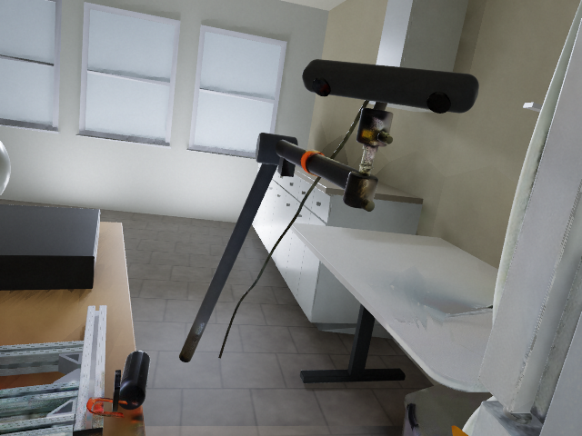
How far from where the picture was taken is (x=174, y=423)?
168.7 centimetres

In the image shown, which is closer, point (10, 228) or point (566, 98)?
point (566, 98)

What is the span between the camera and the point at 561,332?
308 millimetres

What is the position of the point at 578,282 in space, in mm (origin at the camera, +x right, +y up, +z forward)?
(203, -45, 299)

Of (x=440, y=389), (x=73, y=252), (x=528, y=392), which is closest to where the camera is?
(x=528, y=392)

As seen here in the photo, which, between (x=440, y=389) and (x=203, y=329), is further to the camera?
(x=440, y=389)

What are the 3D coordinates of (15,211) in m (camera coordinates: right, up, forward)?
(-0.863, 0.021, 1.329)

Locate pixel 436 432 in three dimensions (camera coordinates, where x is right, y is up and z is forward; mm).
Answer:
(465, -685, 1350)

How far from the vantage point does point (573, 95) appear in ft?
1.002

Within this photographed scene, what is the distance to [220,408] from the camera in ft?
5.955

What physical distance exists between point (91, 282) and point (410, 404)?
3.646ft

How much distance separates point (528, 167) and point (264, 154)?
370mm

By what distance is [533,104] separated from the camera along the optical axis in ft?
3.496

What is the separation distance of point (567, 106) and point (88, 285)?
1087mm

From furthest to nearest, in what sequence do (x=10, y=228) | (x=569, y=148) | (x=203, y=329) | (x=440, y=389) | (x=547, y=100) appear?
(x=440, y=389) > (x=10, y=228) > (x=203, y=329) > (x=547, y=100) > (x=569, y=148)

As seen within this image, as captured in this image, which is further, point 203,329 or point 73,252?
point 73,252

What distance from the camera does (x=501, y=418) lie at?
349 millimetres

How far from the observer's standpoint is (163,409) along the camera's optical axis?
175.7cm

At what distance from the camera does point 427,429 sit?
136.1 centimetres

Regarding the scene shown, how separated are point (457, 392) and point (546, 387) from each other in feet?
4.765

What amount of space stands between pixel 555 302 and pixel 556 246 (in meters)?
0.042

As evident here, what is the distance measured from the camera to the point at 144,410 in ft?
5.693

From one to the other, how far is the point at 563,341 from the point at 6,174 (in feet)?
1.997
